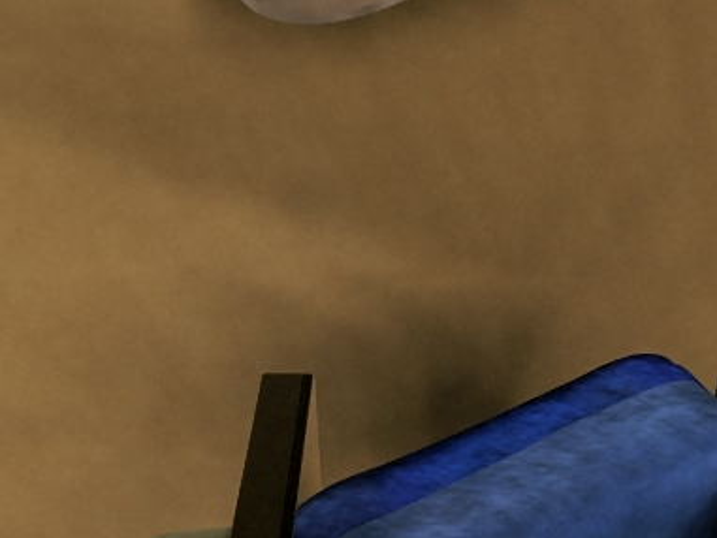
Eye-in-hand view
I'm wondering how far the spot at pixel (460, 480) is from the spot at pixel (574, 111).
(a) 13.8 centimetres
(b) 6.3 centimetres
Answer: b
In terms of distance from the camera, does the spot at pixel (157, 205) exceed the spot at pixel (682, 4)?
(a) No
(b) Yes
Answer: b
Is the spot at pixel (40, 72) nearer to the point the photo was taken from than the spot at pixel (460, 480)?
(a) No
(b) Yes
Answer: a
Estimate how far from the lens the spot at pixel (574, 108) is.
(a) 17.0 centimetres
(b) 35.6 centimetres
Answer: a
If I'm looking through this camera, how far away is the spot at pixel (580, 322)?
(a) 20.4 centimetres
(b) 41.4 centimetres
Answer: a
